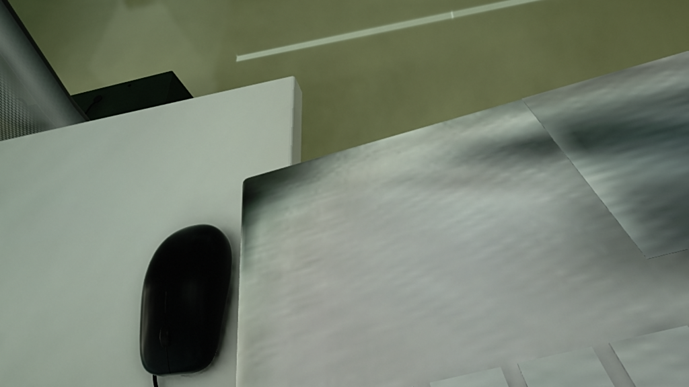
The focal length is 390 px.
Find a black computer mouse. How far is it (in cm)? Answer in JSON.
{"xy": [176, 288], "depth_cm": 27.2}
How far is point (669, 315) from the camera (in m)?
0.081
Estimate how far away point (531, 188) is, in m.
0.108
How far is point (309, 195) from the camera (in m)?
0.127
